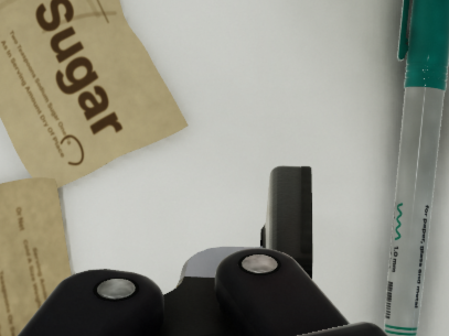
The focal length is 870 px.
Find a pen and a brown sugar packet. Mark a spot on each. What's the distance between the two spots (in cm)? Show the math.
Pen: at (414, 191), depth ≈ 25.8 cm
Brown sugar packet: at (31, 45), depth ≈ 25.8 cm
Difference across the image ≈ 12.1 cm
Depth difference = 25.8 - 25.8 = 0.0 cm
Straight-line distance = √(difference across the image² + depth difference²) = √(12.1² + 0.0²) = 12.1 cm
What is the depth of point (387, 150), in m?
0.268
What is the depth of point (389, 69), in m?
0.268
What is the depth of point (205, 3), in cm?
26.4
